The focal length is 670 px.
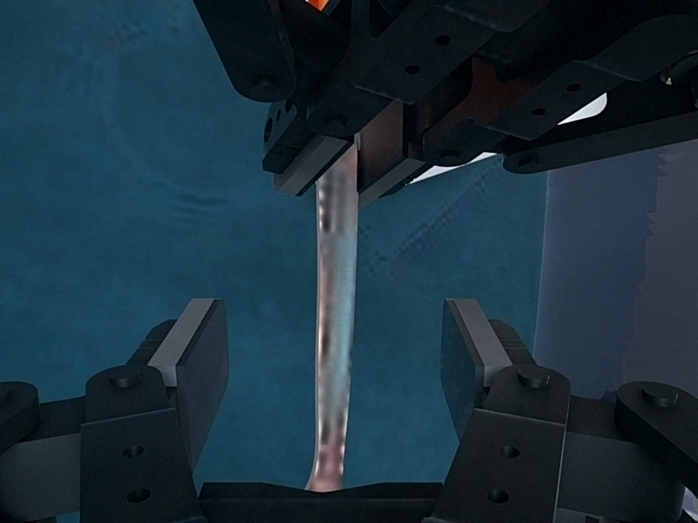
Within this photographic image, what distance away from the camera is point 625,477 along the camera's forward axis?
10.3 cm

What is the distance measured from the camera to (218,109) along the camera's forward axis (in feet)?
0.924

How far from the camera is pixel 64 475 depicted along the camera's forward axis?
10.4 cm

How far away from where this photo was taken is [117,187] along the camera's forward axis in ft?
0.855

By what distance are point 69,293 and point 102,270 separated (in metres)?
0.015

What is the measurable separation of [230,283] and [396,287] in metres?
0.079

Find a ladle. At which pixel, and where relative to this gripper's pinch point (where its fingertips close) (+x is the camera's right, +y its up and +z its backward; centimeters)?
[331,281], offset (-0.1, 1.4, -1.0)

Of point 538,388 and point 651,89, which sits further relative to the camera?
point 651,89

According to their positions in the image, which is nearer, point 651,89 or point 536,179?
point 651,89

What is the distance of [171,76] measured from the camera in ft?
0.899

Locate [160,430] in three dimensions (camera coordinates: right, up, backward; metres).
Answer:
(-0.024, -0.022, -0.085)

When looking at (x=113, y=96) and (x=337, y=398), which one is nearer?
(x=337, y=398)

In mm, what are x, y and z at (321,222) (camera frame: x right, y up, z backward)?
(-7, 10, -166)

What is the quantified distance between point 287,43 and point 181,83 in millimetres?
170

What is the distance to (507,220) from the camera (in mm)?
344

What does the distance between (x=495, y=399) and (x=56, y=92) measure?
8.63 inches

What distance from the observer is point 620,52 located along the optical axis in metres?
0.103

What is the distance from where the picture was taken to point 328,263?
0.534 feet
